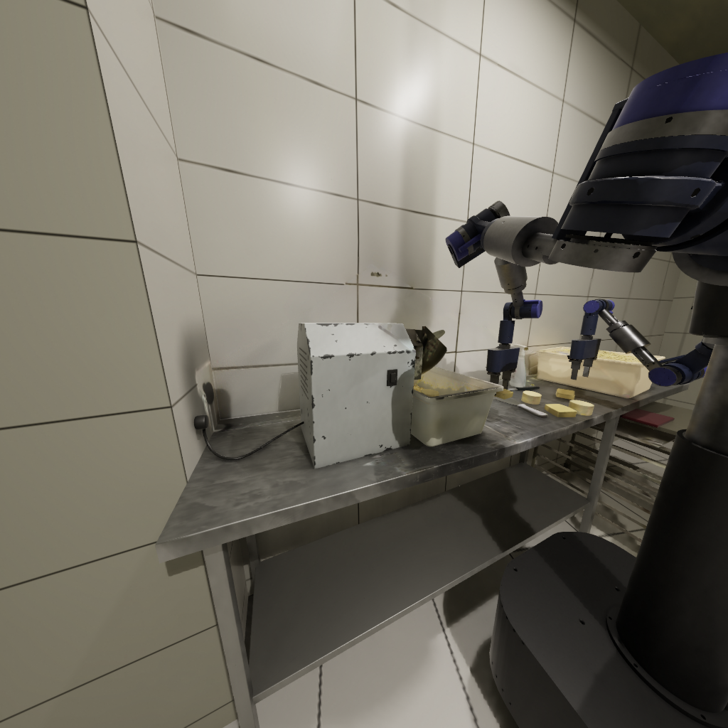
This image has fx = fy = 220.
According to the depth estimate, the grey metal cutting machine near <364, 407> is 23.1 inches from the camera.
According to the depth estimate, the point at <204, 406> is 26.1 inches from the camera.
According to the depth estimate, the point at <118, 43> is 15.7 inches from the camera.
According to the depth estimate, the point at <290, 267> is 32.0 inches from the camera.
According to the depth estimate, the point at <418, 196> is 37.4 inches from the camera.
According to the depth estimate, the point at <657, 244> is 10.5 inches from the camera.
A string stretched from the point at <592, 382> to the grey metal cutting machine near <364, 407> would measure 52.1 inches.
